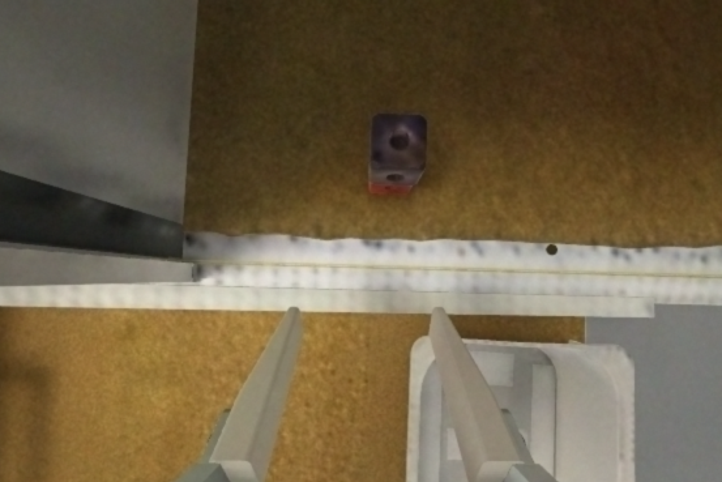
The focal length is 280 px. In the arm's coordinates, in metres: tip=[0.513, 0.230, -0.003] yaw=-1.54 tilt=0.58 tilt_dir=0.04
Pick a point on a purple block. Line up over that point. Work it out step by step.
Purple block: at (400, 141)
Where the gripper would land: (365, 302)
Error right in the picture: about 0.021 m
Error up in the picture: about 0.106 m
Picture right, in the arm's axes = (cos(yaw), sin(yaw)) = (cos(-1.54), sin(-1.54)) = (0.031, -1.000)
Picture up, in the arm's axes = (-sin(yaw), cos(yaw)) = (1.000, 0.031)
Move = error right * picture right + error up * picture up = 0.021 * (0.031, -1.000) + 0.106 * (1.000, 0.031) = (0.107, -0.018) m
New position = tip + move = (0.513, 0.230) + (0.107, -0.018) = (0.620, 0.212) m
Length of the move = sqrt(0.107^2 + (-0.018)^2) = 0.109 m
Lined up before the move (within 0.02 m)? 0.109 >= 0.02, so no
